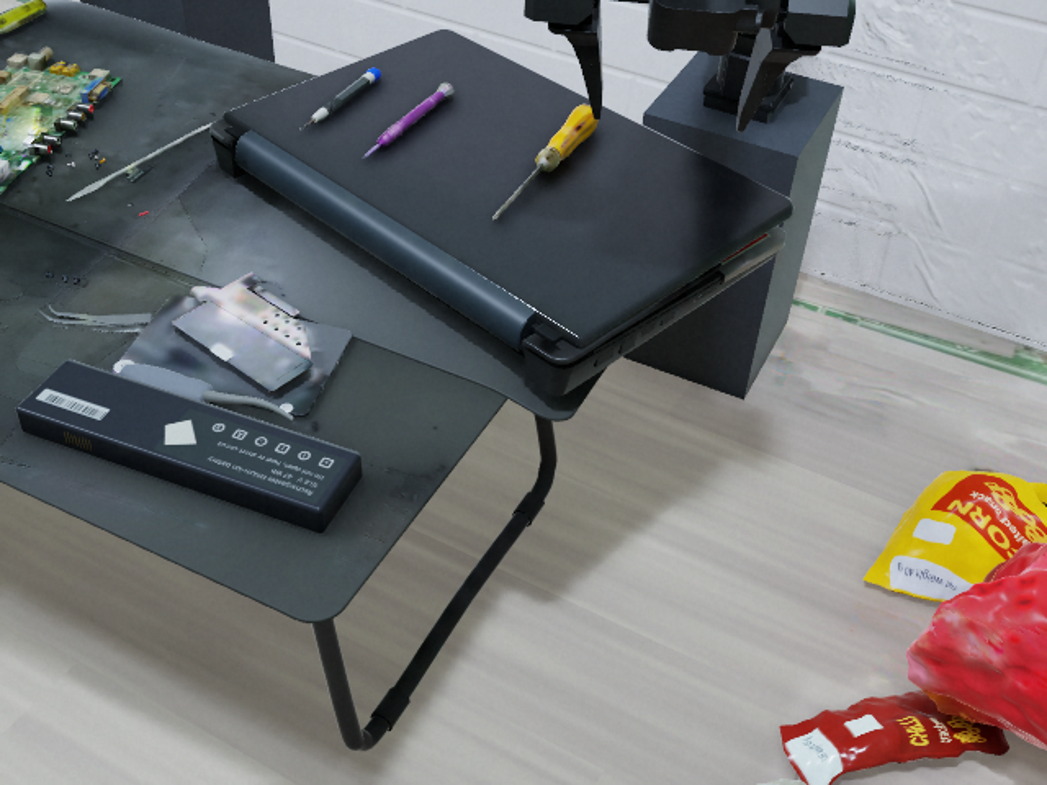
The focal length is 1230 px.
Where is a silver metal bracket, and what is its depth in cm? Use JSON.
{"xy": [252, 344], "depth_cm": 79.7}
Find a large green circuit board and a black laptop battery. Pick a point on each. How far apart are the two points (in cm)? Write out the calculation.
Large green circuit board: pixel (30, 128), depth ≈ 99.3 cm
Black laptop battery: pixel (103, 416), depth ≈ 73.1 cm
Gap across the image ≈ 27.1 cm
Depth gap = 99.3 - 73.1 = 26.2 cm
Total distance = √(gap across the image² + depth gap²) = √(27.1² + 26.2²) = 37.7 cm
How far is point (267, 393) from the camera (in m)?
0.778
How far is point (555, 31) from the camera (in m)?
0.709
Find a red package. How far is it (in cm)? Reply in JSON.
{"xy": [851, 743], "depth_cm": 89.4}
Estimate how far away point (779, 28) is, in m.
0.712
